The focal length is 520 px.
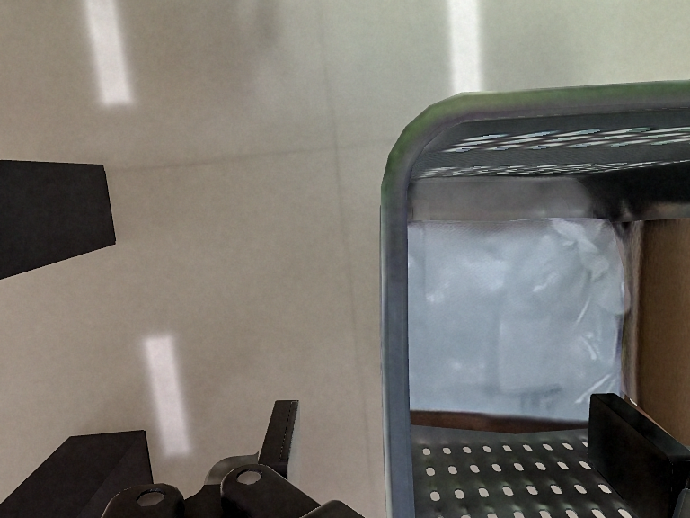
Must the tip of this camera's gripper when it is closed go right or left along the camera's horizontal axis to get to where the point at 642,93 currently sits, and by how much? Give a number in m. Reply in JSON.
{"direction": "right", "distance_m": 0.105}

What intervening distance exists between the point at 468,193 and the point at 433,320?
0.183 m

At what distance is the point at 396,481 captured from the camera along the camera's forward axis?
0.761 feet

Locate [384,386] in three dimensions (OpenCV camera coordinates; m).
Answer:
(0.019, 0.060, 0.245)

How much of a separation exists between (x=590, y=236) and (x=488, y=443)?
0.300 meters

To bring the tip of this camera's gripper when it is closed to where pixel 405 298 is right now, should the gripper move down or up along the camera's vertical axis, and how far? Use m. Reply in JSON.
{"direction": "up", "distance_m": 0.029}

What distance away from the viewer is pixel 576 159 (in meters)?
0.434

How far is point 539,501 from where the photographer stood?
57.0cm

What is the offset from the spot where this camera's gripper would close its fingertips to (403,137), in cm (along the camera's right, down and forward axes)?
(-0.3, -10.2, 6.6)

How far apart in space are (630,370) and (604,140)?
1.263 ft

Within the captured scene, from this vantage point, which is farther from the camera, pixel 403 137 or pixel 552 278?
pixel 552 278

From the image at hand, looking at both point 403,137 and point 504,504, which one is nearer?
point 403,137

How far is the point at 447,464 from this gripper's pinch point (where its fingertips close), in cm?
52.8

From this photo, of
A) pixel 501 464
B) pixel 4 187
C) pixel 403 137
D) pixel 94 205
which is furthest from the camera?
pixel 94 205

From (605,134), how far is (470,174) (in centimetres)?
30.4

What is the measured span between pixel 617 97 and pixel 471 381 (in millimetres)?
496

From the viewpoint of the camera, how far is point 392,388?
0.793ft

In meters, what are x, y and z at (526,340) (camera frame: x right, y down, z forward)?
(0.232, 0.104, 0.657)

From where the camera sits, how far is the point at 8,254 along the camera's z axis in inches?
19.89

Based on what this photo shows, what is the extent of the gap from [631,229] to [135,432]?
74.3 centimetres

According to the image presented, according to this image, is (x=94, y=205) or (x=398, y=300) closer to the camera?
(x=398, y=300)

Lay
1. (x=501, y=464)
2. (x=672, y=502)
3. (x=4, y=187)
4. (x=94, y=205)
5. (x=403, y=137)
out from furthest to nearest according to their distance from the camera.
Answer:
(x=94, y=205) → (x=501, y=464) → (x=4, y=187) → (x=403, y=137) → (x=672, y=502)

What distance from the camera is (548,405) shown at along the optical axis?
0.658 meters

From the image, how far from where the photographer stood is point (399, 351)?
243 mm

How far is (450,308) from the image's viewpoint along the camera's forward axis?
661mm

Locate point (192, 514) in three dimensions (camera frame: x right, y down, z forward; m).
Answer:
(-0.030, 0.051, 0.102)

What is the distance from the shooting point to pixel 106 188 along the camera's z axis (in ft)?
2.397
